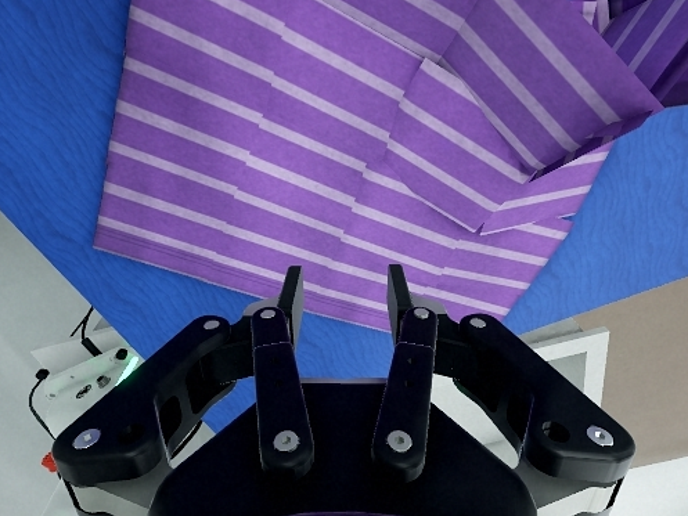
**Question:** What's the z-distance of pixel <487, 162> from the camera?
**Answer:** 24 centimetres

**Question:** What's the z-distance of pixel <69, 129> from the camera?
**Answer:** 24 centimetres

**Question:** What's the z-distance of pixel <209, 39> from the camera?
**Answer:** 22 centimetres

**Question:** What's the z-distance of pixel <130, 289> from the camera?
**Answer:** 31 centimetres

